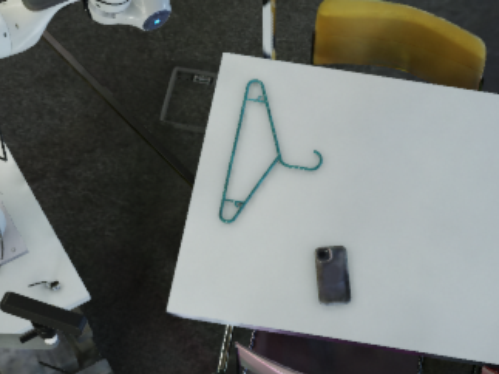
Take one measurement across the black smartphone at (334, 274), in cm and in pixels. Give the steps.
Actual size ≈ 7.9 cm
Edge pixels: (317, 276), (349, 274)
Size in the image = √((349 − 317)² + (276 − 274)²) = 32 px
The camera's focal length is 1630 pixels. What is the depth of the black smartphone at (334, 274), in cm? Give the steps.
Distance from the camera = focal length × actual size ÷ size in the image = 1630 × 7.9 ÷ 32 = 402.4 cm
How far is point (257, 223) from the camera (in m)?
4.091
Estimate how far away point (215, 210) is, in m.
4.104
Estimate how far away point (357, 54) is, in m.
4.529
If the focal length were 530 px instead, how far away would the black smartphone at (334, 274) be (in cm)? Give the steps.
Distance from the camera = focal length × actual size ÷ size in the image = 530 × 7.9 ÷ 32 = 130.8 cm
